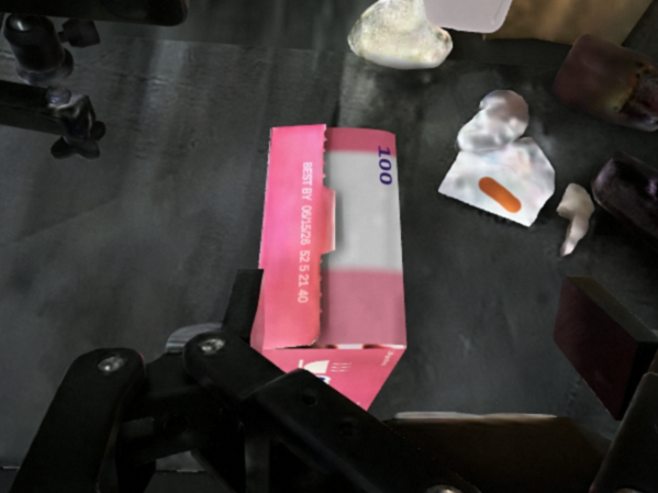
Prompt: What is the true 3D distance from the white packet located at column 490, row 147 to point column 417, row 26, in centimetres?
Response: 12.5 cm

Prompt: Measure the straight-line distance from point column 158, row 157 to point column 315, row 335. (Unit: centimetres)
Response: 28.8 cm

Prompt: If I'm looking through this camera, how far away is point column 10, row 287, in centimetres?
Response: 39.1 cm

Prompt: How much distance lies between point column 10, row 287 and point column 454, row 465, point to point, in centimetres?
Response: 39.1 cm

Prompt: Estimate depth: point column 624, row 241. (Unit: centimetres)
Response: 46.2 cm

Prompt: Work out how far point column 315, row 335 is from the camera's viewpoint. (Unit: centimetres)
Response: 23.1 cm

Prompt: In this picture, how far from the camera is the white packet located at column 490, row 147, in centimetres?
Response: 48.4 cm

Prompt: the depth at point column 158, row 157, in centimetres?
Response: 45.9 cm

